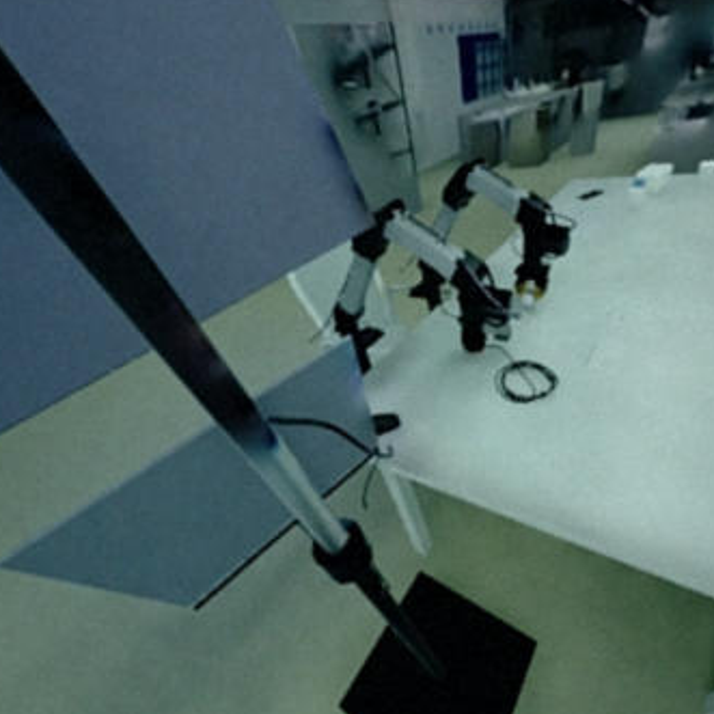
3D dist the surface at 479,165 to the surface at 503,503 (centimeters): 91
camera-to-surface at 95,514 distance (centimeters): 33
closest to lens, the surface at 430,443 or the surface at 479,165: surface at 430,443
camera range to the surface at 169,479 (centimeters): 36
